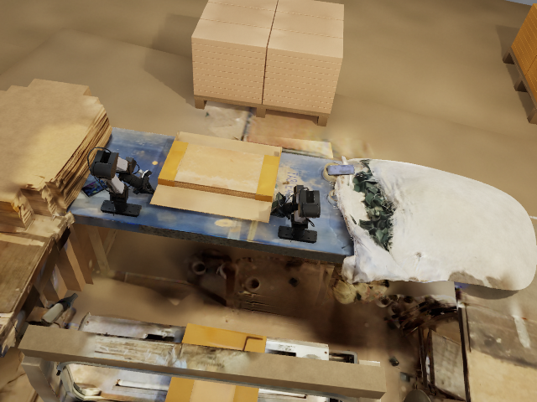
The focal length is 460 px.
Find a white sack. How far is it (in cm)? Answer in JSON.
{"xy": [413, 236], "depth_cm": 220.0}
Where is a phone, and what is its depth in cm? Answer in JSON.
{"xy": [336, 170], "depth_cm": 264.6}
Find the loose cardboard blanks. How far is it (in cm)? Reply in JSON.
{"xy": [42, 224], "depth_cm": 225.9}
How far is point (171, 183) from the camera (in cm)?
248.6
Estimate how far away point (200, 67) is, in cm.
386.5
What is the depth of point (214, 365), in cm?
137.2
